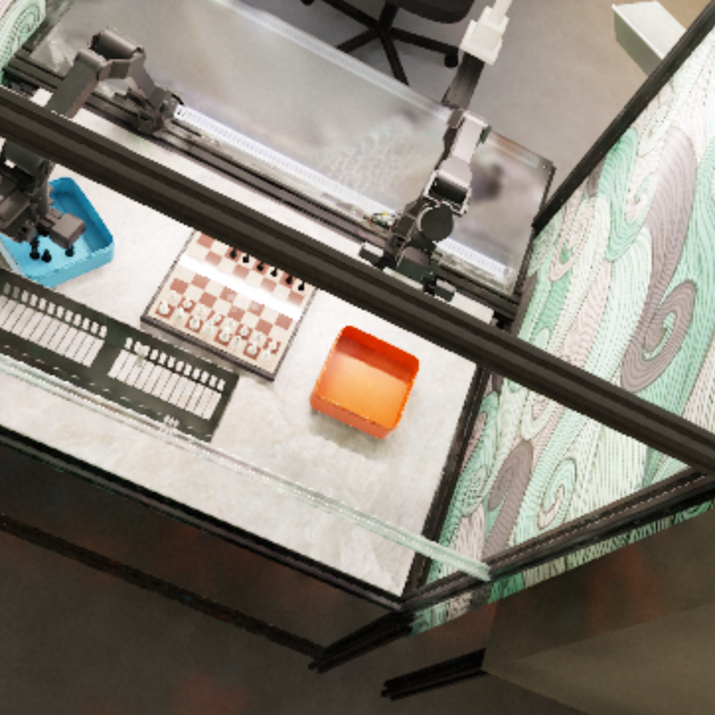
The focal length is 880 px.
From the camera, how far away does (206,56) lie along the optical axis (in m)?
2.08

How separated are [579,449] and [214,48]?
4.460ft

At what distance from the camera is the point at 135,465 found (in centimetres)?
163.8

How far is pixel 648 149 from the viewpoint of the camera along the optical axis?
63.98 inches

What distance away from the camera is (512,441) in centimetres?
163.6

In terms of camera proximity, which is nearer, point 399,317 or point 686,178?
point 399,317

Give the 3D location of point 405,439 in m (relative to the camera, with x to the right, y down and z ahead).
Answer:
(0.102, 0.170, 1.814)

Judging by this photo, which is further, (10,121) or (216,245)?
(216,245)

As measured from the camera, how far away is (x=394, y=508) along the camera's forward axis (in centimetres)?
174.3

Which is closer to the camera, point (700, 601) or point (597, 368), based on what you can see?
point (700, 601)

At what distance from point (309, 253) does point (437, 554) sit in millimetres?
665

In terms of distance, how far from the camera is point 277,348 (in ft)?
5.91

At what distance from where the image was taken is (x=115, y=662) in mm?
2193

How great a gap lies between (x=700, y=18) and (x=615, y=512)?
3.307 feet

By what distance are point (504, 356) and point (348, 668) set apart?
68.87 inches

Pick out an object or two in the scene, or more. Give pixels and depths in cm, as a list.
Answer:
- orange bin (378, 390): 184.0 cm
- chess board (230, 297): 181.8 cm

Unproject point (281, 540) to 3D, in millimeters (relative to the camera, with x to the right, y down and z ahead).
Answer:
(-140, 342, 1654)

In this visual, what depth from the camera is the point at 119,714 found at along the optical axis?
2.15m
